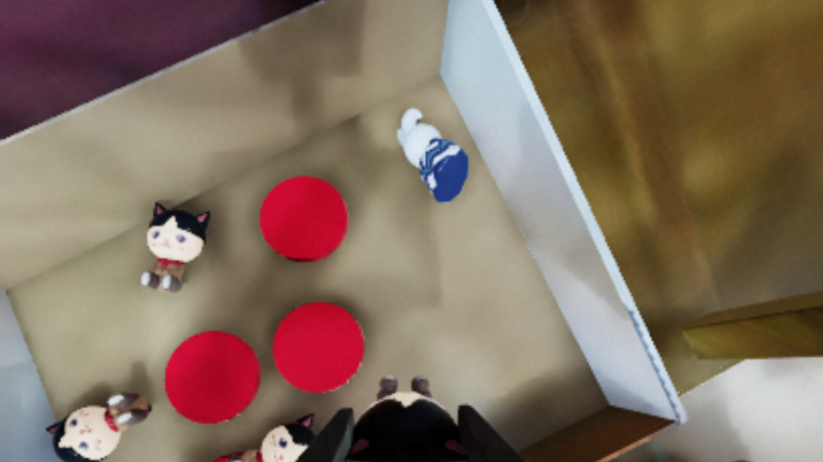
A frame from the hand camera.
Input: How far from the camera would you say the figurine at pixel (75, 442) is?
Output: 20.3 cm
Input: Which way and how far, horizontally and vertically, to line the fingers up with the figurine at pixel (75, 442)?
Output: left: 14.5 cm, down: 6.9 cm
